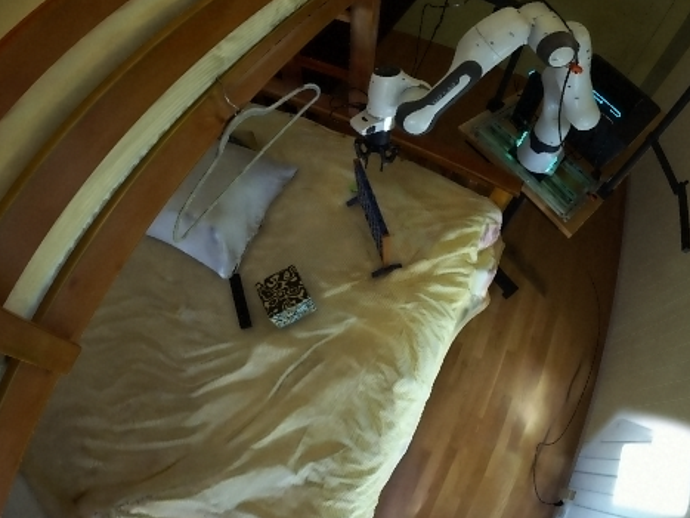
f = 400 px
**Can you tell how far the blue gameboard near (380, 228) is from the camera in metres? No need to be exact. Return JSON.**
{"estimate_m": 1.02}

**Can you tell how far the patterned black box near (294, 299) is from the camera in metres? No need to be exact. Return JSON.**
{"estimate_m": 1.08}

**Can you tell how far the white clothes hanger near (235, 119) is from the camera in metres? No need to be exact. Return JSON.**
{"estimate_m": 0.68}

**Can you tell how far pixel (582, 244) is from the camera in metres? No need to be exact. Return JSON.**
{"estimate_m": 2.16}

